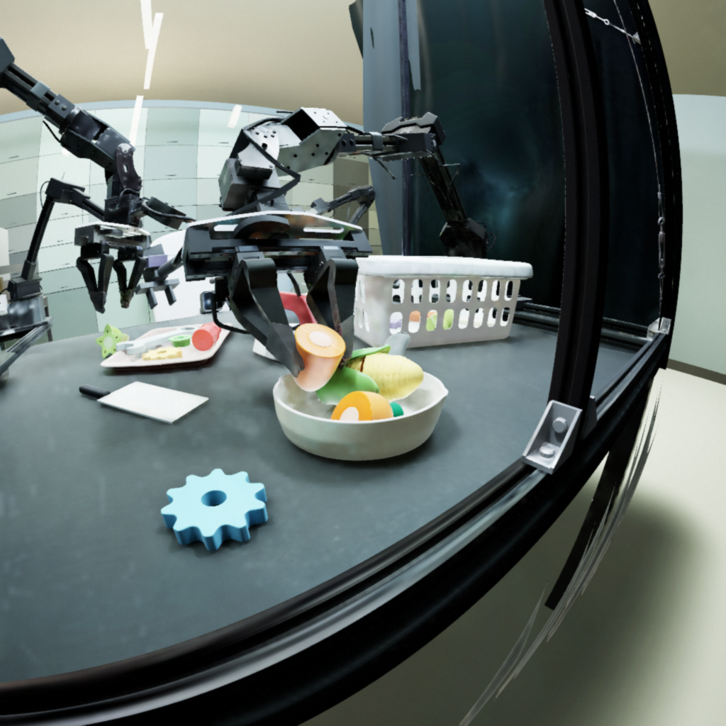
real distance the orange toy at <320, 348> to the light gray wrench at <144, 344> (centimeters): 32.4
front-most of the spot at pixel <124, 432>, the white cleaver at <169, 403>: spot at pixel <124, 432>
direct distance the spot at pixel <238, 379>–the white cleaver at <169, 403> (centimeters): 8.3
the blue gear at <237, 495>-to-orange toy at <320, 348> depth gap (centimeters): 6.7
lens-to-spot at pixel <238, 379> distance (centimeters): 34.9
